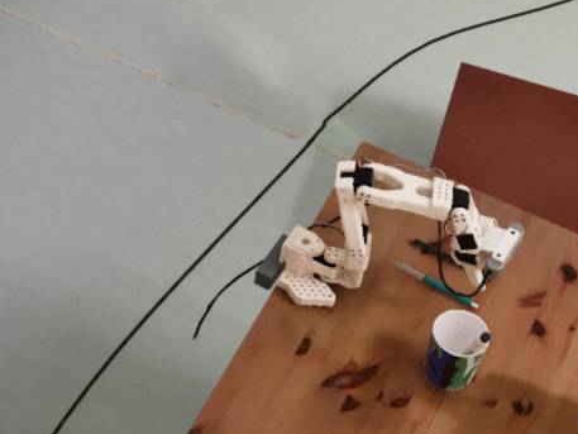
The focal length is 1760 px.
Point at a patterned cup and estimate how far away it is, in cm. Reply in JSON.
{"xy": [445, 368], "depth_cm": 247.2}
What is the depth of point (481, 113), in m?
3.522
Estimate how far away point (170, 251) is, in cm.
354.2
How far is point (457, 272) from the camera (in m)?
2.671
